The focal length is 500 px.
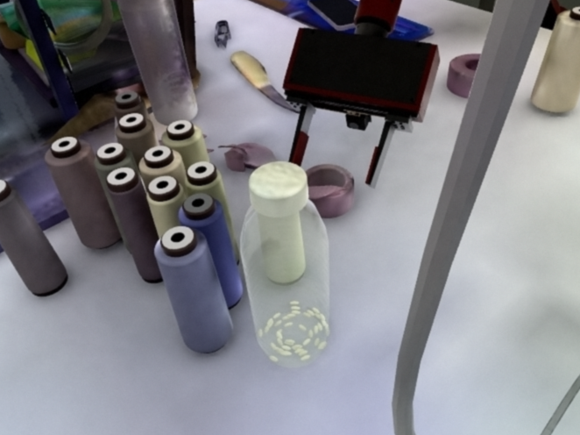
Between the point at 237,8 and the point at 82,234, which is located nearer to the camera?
the point at 82,234

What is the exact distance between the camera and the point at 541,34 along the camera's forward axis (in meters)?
0.85

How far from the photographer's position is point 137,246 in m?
0.47

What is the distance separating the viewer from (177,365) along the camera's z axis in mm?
441

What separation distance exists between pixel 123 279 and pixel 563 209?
475mm

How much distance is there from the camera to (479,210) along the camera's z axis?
0.55 metres

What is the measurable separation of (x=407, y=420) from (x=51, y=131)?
72.7cm

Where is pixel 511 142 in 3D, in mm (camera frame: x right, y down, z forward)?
(282, -95, 640)

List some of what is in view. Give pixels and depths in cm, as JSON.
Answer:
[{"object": "grey-brown thread cone", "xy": [0, 211], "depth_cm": 43.3}, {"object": "cream thread cone", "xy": [572, 24], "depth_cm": 59.9}, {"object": "periwinkle thread cone", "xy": [202, 313], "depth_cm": 40.5}, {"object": "clear plastic bottle", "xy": [290, 339], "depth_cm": 39.4}, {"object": "dark-lidded bottle", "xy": [175, 85], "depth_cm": 68.1}]

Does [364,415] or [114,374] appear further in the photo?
[114,374]

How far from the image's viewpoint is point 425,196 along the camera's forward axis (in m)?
0.58

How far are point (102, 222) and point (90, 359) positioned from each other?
0.469 ft

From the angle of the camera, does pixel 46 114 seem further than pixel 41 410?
Yes

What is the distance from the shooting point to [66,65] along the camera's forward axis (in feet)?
2.14

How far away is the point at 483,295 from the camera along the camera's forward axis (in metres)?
0.47

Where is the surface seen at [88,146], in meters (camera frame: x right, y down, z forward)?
(-0.195, -0.068, 0.485)

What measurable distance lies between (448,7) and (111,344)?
86.0 centimetres

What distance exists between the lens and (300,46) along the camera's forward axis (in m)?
0.58
